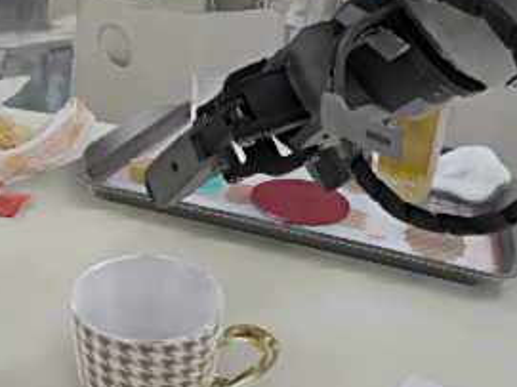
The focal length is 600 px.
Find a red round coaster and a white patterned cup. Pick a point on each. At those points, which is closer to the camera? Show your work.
Red round coaster: pixel (279, 203), depth ≈ 52.9 cm
White patterned cup: pixel (134, 304), depth ≈ 35.3 cm
Comparison: 35.3 < 52.9
Closer: white patterned cup
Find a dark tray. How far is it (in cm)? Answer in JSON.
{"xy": [111, 161], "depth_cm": 58.3}
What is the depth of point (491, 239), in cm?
50.5
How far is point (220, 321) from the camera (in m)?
0.299
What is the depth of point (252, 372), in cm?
29.8
